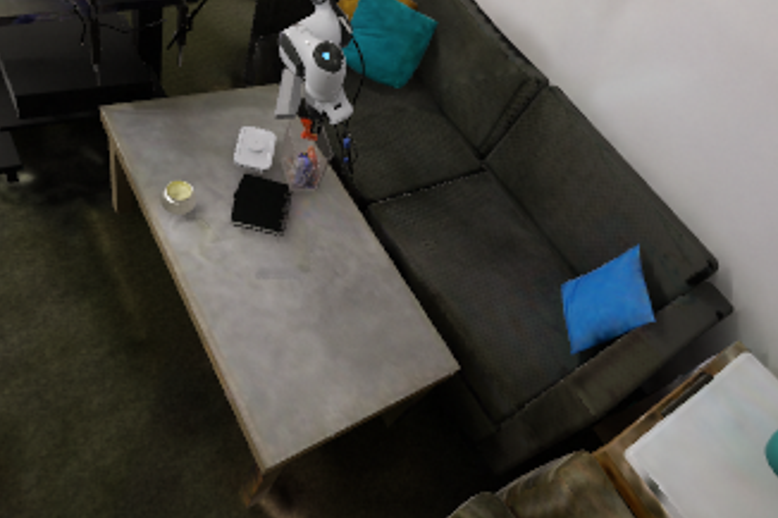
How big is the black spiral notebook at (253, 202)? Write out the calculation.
Real size ≈ 14.8 cm
Endpoints: (234, 198), (288, 211)
Apparent size = √((288 − 234)² + (211 − 198)²) = 56 px
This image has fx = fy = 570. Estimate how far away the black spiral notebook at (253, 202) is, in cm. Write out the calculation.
Distance = focal length × real size / apparent size = 570 × 14.8 / 56 = 150.6 cm
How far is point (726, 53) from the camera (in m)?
1.604
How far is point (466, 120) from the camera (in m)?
2.092
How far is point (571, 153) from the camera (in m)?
1.851
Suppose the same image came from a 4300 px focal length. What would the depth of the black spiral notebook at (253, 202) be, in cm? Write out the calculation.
Distance = focal length × real size / apparent size = 4300 × 14.8 / 56 = 1136.4 cm
